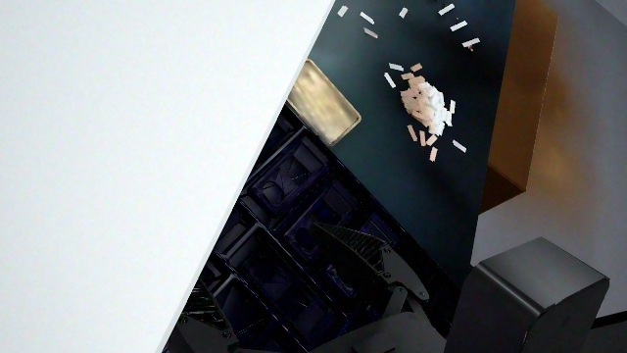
The rectangular dish at (325, 119) has a depth from the camera of 682 mm.
Depth comparison of the point at (244, 45) and the point at (474, 229): the farther is the point at (474, 229).
Looking through the camera, the point at (272, 236) is about 576 mm away.
The distance from the camera to the point at (3, 225) comes out to 155 mm.
The z-distance from the camera to the point at (202, 108) is 200 mm.
Between the point at (334, 340) and the point at (501, 12), the one lying at greater depth is the point at (501, 12).
